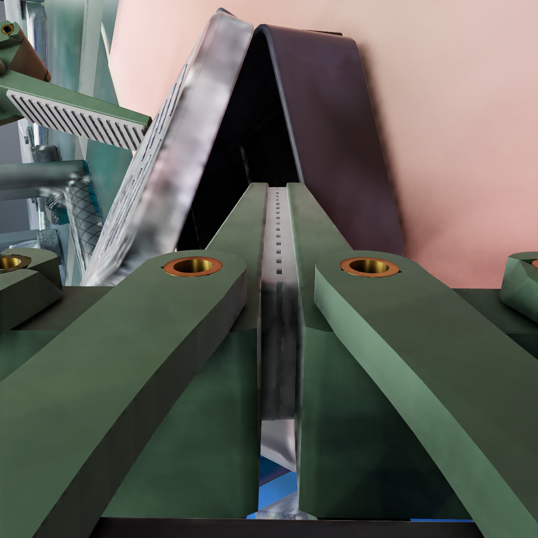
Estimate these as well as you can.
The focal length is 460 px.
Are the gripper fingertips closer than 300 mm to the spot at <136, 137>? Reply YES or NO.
YES

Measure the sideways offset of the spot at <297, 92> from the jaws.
right 6 mm

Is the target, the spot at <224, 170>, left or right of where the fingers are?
left

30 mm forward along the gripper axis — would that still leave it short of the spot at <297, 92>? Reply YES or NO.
NO

